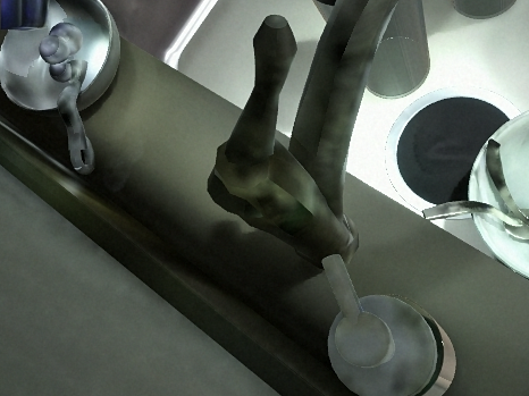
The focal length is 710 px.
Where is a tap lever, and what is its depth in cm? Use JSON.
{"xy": [271, 61], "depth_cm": 34.0}
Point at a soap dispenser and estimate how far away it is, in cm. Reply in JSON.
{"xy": [408, 354], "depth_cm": 37.6}
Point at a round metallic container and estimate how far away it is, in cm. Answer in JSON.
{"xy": [61, 41], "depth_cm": 59.3}
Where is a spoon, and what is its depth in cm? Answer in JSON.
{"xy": [518, 226], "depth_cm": 64.6}
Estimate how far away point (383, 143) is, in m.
0.75
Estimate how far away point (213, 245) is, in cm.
56.7
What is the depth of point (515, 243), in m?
0.64
